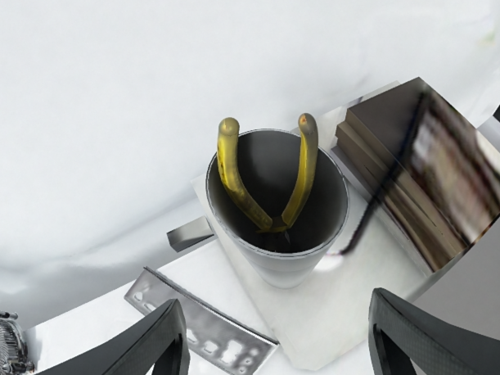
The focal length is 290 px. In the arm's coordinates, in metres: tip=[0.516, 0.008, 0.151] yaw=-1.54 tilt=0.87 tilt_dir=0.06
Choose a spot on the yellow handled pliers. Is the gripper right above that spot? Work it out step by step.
Yellow handled pliers: at (225, 133)
Where the gripper would land: (283, 328)
Error right in the picture ≈ -0.020 m
Error up in the picture ≈ 0.086 m
Picture right, in the arm's axes = (cos(yaw), sin(yaw)) = (cos(-1.54), sin(-1.54)) = (0.031, -1.000)
Picture up, in the arm's axes = (-sin(yaw), cos(yaw)) = (1.000, 0.031)
Move = error right * picture right + error up * picture up = -0.020 * (0.031, -1.000) + 0.086 * (1.000, 0.031) = (0.085, 0.023) m
Goal = tip + move = (0.516, 0.008) + (0.085, 0.023) = (0.601, 0.031) m
Distance to move = sqrt(0.085^2 + 0.023^2) = 0.088 m
Lined up (within 0.02 m)? 0.088 >= 0.02, so no
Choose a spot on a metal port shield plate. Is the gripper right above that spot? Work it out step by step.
Metal port shield plate: at (203, 325)
Where the gripper would land: (283, 328)
Error right in the picture ≈ -0.082 m
Error up in the picture ≈ 0.005 m
Picture right, in the arm's axes = (cos(yaw), sin(yaw)) = (cos(-1.54), sin(-1.54)) = (0.031, -1.000)
Picture up, in the arm's axes = (-sin(yaw), cos(yaw)) = (1.000, 0.031)
Move = error right * picture right + error up * picture up = -0.082 * (0.031, -1.000) + 0.005 * (1.000, 0.031) = (0.002, 0.082) m
Goal = tip + move = (0.516, 0.008) + (0.002, 0.082) = (0.518, 0.090) m
Distance to move = sqrt(0.002^2 + 0.082^2) = 0.082 m
Lined up (within 0.02 m)? 0.082 >= 0.02, so no
